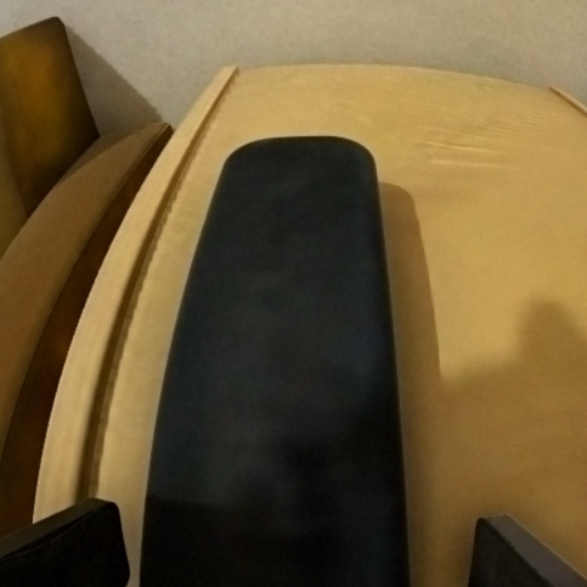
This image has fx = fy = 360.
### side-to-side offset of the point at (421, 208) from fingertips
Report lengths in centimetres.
For the point at (421, 208): 4.8 cm right.

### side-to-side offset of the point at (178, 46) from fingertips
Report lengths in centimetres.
For the point at (178, 46): 15.3 cm left.

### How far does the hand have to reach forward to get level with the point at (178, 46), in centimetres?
16.3 cm in the pointing direction.

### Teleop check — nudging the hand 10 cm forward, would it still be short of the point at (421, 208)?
No.

